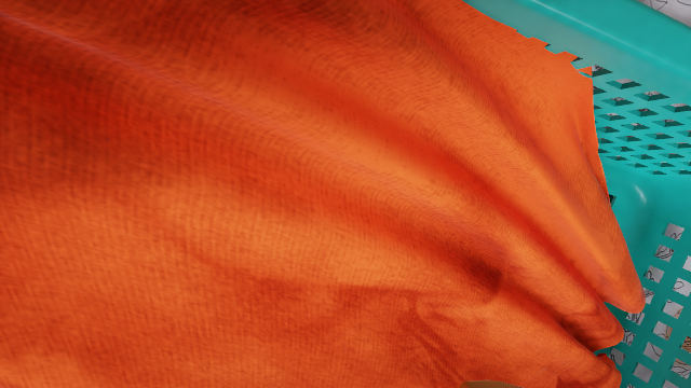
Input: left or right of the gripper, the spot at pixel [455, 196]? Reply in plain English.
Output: Right for the spot at pixel [455, 196].
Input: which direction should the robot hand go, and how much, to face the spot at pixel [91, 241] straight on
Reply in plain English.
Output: Shift it 1.8 inches left and 0.2 inches up.
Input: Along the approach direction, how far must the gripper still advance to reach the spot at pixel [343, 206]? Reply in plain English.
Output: Roughly 2.8 inches.
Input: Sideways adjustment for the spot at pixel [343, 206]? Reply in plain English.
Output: About 0.3 inches right.
